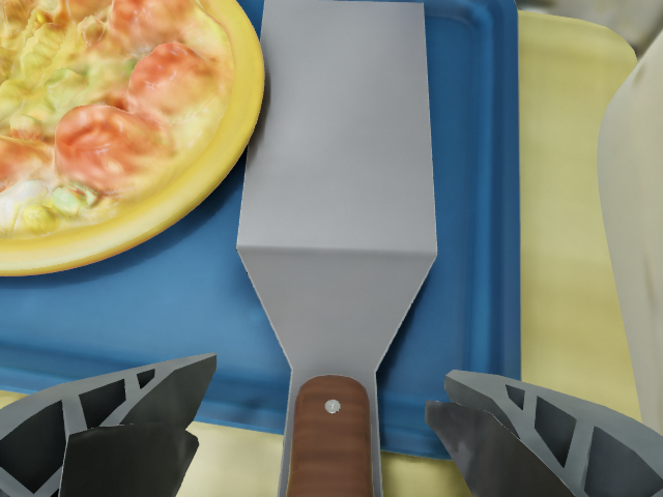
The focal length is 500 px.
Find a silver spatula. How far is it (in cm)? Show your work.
Location: (356, 209)
Endpoints: (236, 248), (436, 248)
Size in the image = 436 - 236 = 200 px
Real size ≈ 7.6 cm
Distance from the camera = focal length · real size / size in the image = 500 · 7.6 / 200 = 19.0 cm
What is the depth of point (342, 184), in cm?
20.1
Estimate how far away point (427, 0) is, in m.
0.240
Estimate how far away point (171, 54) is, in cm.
19.2
